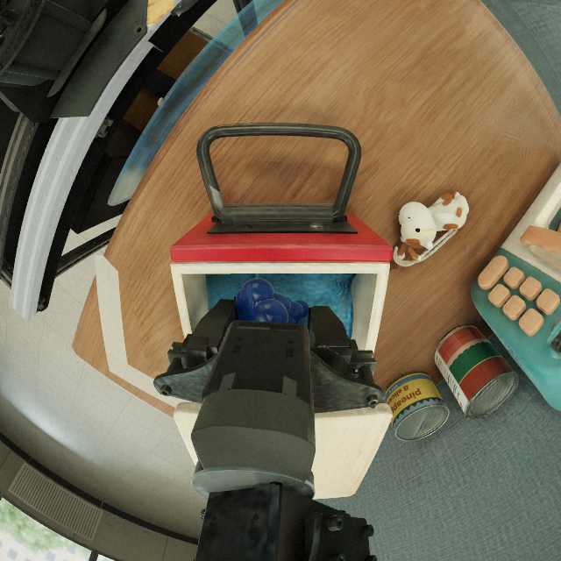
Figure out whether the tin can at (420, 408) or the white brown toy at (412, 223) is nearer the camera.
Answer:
the white brown toy
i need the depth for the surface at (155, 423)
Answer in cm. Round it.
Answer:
134 cm
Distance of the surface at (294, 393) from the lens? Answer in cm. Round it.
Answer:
7 cm
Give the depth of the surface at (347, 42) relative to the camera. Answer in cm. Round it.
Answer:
15 cm
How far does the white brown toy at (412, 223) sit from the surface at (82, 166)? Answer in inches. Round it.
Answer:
12 in
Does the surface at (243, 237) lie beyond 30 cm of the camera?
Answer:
nope
